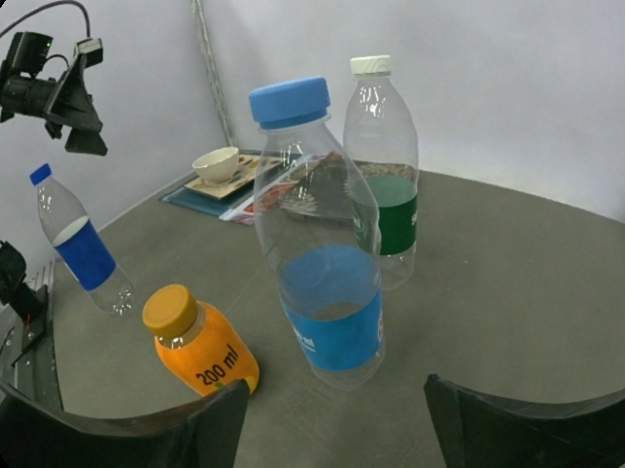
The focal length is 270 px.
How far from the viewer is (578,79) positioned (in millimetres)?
224

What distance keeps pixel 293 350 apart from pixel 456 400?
0.185 meters

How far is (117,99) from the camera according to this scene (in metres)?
0.583

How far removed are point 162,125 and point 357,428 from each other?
0.905 meters

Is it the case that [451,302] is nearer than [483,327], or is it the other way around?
[483,327]

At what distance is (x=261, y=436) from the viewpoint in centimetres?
17.6

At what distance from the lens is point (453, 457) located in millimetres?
72

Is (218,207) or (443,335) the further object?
(218,207)

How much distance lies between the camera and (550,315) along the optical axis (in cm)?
19.4

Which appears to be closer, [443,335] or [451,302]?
[443,335]

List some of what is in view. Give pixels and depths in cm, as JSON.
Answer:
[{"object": "orange bottle cap", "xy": [179, 305], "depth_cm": 15.4}, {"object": "clear bottle", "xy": [329, 248], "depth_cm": 10.9}, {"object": "blue bottle cap", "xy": [300, 93], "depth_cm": 8.8}, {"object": "white dish", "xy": [210, 168], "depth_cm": 55.7}]

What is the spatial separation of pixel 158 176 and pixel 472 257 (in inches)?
34.38

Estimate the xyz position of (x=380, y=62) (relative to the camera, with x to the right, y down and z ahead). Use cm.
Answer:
(4.8, -12.3, 16.2)

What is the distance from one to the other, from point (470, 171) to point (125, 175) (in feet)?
3.012

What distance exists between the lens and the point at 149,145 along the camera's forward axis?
2.339 feet

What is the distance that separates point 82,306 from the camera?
1.139 ft

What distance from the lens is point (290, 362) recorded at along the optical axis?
0.233 m

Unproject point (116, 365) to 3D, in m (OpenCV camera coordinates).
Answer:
(-0.245, 0.163, 0.247)
